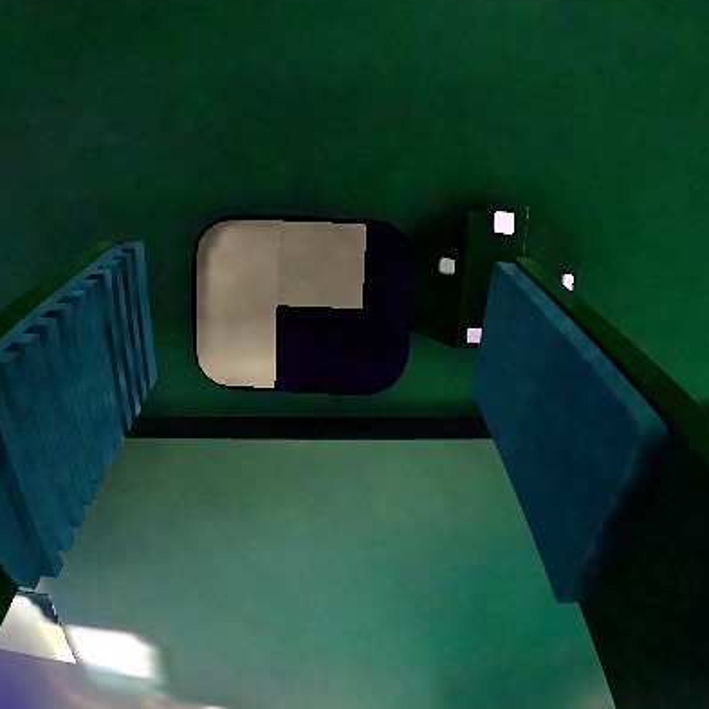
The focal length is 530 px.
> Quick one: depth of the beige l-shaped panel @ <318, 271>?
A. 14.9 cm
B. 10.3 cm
B
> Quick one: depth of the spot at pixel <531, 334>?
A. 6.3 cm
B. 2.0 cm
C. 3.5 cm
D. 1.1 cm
A
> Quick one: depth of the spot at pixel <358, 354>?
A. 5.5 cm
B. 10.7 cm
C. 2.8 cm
B
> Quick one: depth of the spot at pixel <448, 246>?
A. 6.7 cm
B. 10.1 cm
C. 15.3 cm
B
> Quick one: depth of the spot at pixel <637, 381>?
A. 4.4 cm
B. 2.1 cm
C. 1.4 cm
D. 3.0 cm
A
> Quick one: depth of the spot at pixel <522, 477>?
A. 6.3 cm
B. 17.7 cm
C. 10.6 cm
A
